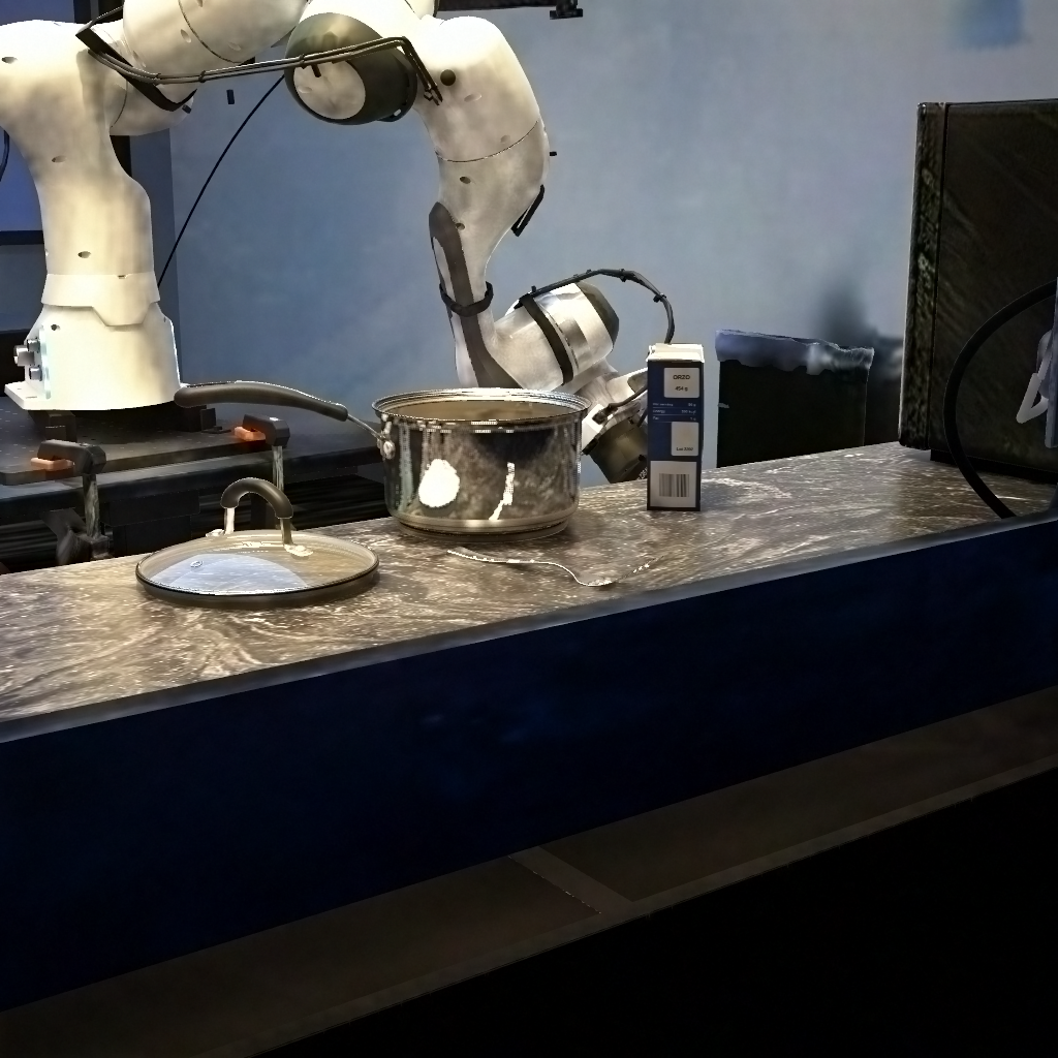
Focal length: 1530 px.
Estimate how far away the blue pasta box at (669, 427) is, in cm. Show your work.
Actual size ≈ 4.7 cm
Opposite edges: (646, 427), (703, 427)
Size in pixels = 703 − 646 = 57 px
Distance = focal length × actual size / size in pixels = 1530 × 4.7 / 57 = 126.2 cm
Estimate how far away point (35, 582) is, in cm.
107.8
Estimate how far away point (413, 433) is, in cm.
117.2
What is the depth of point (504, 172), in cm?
147.9
